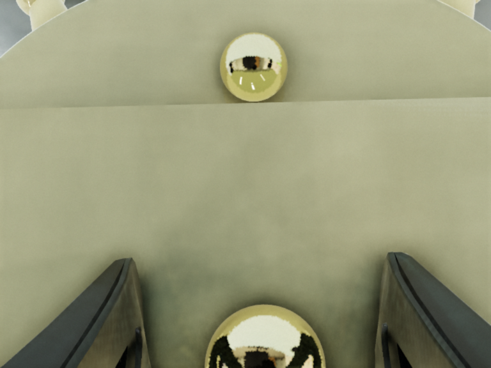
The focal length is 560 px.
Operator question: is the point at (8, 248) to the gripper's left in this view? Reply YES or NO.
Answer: YES
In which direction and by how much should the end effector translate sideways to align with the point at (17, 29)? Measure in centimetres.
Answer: 10.0 centimetres left
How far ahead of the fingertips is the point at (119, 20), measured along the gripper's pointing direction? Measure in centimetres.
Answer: 10.8 centimetres
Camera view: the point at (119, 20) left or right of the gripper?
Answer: left
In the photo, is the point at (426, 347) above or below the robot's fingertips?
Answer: below
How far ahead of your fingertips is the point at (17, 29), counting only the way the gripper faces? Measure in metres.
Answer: 0.167 metres
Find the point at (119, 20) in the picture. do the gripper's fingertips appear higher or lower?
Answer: lower
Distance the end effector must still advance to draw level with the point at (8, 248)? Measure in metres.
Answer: 0.010 metres
